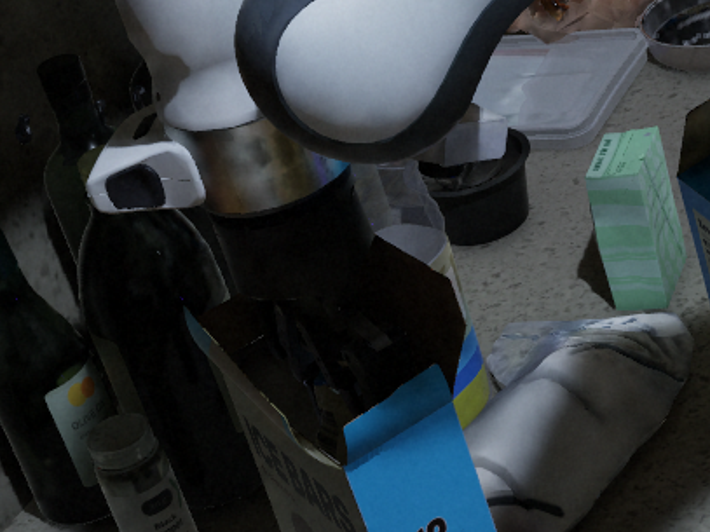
[request] Please report the distance between the lens and point <637, 224>. [cm] Tell me briefly.
[reply] Point <637, 224> has a depth from the camera of 132 centimetres.
[request] Checking: how far is the dark bottle near <30, 395> from my camera right now? [cm] Answer in a sentence.
[reply] As far as I can tell, the dark bottle near <30, 395> is 126 centimetres from the camera.
[request] So how far away from us is point <503, 95> in this picture? [cm] Answer in a sentence.
[reply] The estimated depth of point <503, 95> from the camera is 167 centimetres.
[request] Can you tell how far point <2, 86> is from the camera? [cm] Answer in a sentence.
[reply] Relative to the camera, point <2, 86> sits at a depth of 132 centimetres.
[request] What's the range from the camera to point <32, 25>? [cm] Tell me briefly.
[reply] Point <32, 25> appears at a camera distance of 134 centimetres.
[request] How far does the camera sit from point <72, 213>? [cm] Tell me briefly.
[reply] The camera is separated from point <72, 213> by 132 centimetres.
[request] Relative to the camera, is point <149, 4> nearer than point <583, 442>? True or false?
[reply] True.
